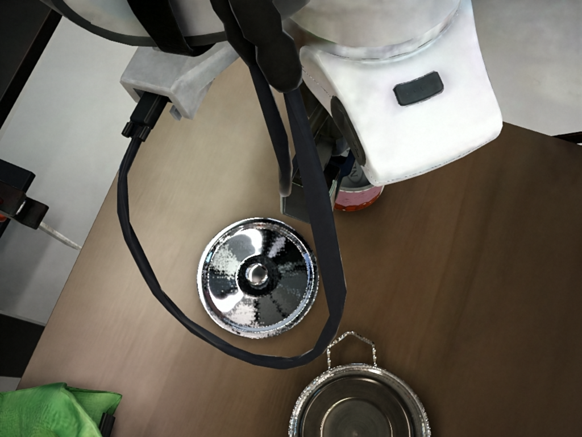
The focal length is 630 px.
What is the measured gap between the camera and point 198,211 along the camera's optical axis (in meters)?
0.52

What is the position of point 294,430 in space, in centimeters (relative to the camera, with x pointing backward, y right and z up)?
(-44.6, 0.2, -15.1)

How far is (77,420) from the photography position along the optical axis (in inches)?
16.88

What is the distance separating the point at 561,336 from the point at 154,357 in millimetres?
316

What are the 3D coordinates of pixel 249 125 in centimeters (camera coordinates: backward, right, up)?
(-54.2, -3.6, 8.0)

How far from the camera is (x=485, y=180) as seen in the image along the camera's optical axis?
1.714 feet

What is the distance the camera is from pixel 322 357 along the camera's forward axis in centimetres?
48.5

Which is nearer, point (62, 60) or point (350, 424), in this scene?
point (350, 424)

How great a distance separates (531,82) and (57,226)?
3.360 feet

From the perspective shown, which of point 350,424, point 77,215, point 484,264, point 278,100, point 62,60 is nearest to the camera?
point 350,424

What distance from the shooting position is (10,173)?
1125mm

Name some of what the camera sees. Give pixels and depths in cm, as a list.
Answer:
- silver pot lid (238, 274): 50.1 cm

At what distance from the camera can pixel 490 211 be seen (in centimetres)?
51.4

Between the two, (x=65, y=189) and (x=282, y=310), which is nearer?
(x=282, y=310)

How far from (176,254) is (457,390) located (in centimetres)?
24.4

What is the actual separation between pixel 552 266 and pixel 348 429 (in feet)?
0.68

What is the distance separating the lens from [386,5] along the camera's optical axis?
236mm

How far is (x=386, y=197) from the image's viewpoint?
520 millimetres
